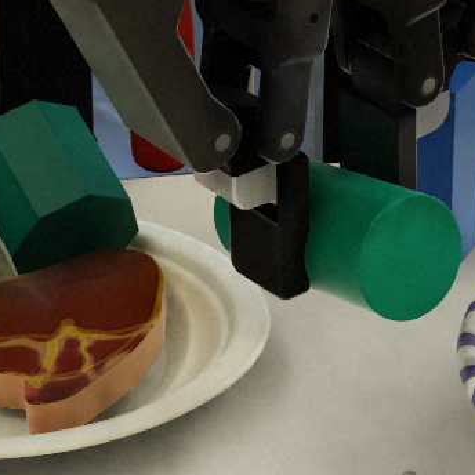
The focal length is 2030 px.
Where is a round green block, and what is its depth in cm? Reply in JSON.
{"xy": [362, 236], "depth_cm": 44.5}
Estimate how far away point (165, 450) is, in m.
0.511
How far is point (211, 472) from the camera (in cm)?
50.1
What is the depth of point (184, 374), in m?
0.537
